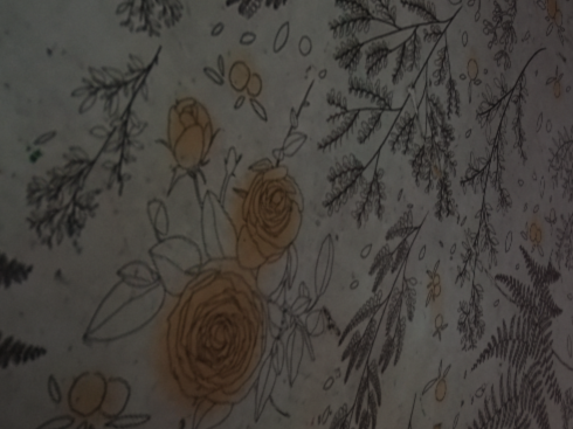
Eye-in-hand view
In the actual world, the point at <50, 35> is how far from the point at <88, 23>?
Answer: 1.1 centimeters
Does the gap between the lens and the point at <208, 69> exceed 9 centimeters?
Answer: yes
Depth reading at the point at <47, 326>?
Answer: 18.2 centimeters
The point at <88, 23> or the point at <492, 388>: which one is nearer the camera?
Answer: the point at <88, 23>
